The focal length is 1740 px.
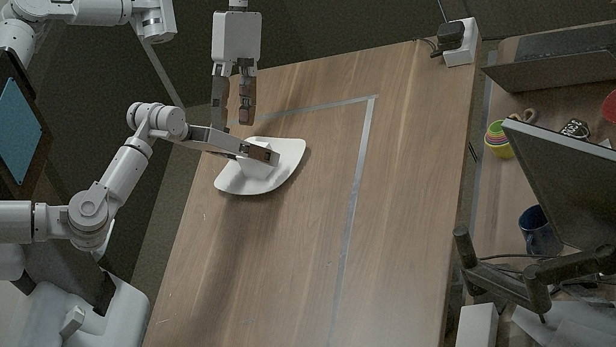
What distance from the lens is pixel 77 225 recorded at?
3.716m

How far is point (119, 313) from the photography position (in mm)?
4436

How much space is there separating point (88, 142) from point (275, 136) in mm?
1266

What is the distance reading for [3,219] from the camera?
3727 mm

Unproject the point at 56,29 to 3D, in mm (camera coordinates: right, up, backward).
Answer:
(-812, 465, -5604)

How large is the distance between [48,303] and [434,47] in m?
1.184

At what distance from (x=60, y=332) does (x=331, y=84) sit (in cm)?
97.3

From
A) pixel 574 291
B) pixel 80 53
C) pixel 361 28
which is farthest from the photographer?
pixel 361 28

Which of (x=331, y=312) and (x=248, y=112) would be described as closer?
(x=331, y=312)

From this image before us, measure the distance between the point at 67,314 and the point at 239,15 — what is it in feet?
2.821

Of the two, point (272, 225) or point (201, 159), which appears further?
point (201, 159)

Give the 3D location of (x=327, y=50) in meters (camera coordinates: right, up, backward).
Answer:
(0.069, 0.433, -6.120)

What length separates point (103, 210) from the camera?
146.64 inches

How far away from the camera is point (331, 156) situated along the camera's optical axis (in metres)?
4.343

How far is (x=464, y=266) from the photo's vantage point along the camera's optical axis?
12.418ft

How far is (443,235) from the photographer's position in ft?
12.998

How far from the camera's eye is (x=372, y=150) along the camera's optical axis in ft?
14.107
